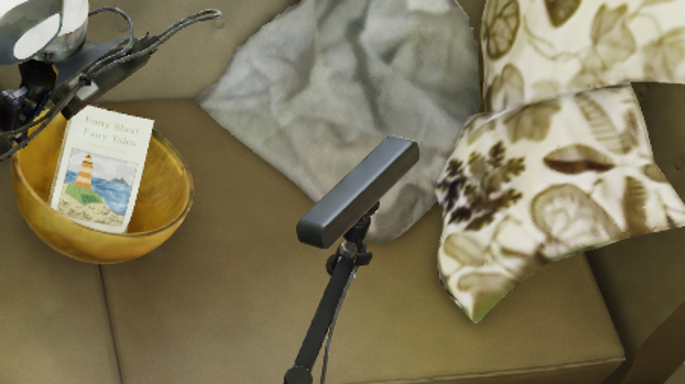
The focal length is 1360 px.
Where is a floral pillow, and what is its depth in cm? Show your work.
Pixel: (552, 199)
Endpoints: (442, 233), (648, 139)
Apparent size = sqrt((648 - 442)^2 + (233 - 139)^2) = 226 px
Actual size: about 33.7 cm
Depth = focal length * actual size / apparent size = 1360 * 33.7 / 226 = 202.8 cm
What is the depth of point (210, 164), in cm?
223.4
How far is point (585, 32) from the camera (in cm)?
205.4
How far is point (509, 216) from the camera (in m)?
2.089
